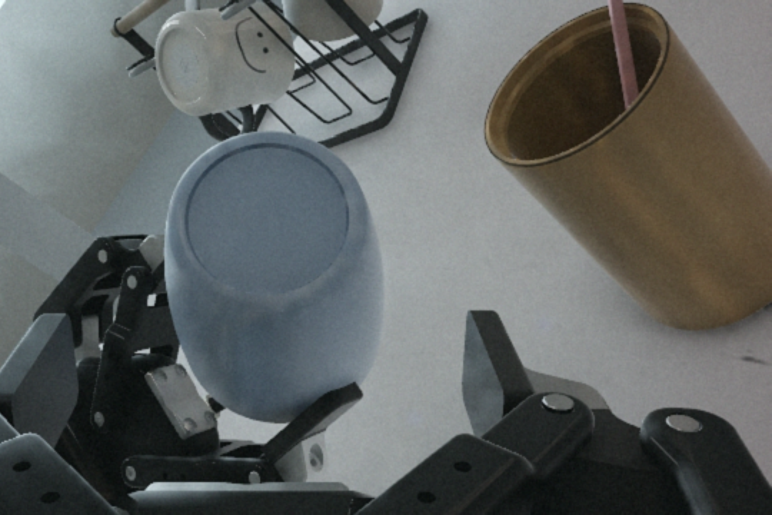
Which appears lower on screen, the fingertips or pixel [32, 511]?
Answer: pixel [32, 511]
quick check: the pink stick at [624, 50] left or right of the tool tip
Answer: right
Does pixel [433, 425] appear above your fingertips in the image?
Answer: no
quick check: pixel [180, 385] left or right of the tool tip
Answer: left
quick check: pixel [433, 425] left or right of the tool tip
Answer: right
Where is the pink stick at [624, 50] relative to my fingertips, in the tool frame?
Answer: right by 5.4 inches; up by 1.6 inches; forward by 6.8 inches
